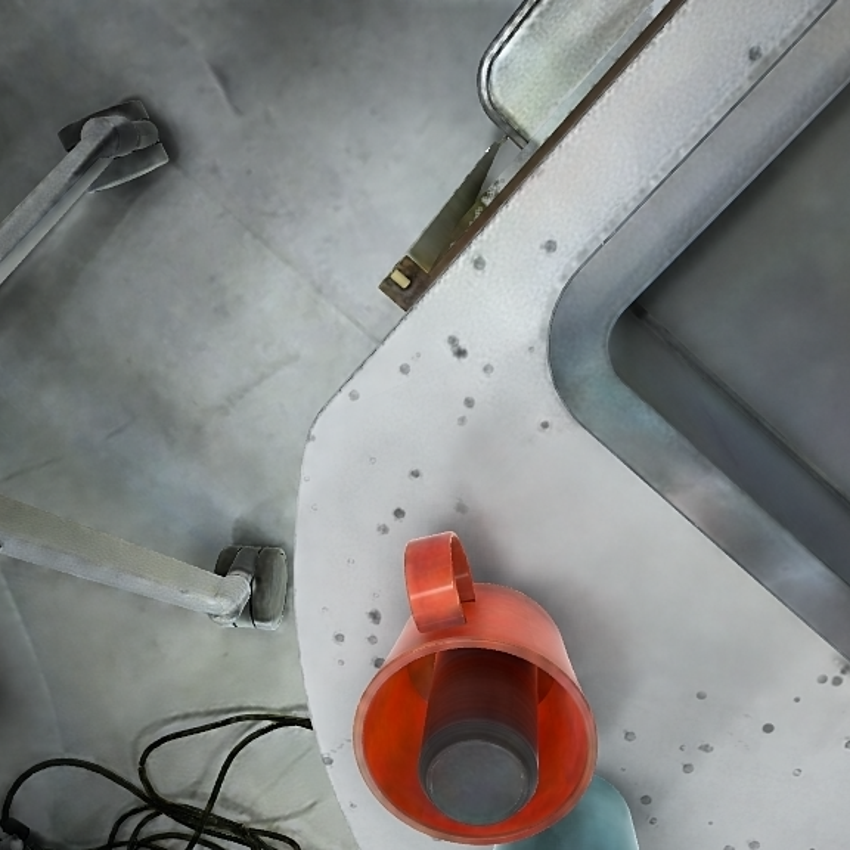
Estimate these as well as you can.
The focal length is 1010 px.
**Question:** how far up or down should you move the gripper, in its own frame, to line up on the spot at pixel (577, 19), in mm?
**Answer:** Up: 112 millimetres.

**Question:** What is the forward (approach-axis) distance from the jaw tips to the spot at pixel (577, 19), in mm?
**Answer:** 277 millimetres.

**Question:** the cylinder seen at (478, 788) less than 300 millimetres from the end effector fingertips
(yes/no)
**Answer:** Yes.

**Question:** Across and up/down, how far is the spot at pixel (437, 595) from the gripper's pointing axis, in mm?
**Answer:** Left: 6 millimetres, down: 43 millimetres.

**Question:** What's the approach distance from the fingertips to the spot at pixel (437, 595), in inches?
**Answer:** 5.5 inches.

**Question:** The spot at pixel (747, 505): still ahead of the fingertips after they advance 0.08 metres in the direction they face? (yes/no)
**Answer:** Yes.

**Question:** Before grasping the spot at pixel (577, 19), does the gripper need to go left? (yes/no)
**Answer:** No.

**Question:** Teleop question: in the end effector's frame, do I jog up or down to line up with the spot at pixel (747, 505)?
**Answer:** Down.

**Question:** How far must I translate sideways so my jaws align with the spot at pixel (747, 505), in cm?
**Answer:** Right: 7.3 centimetres.

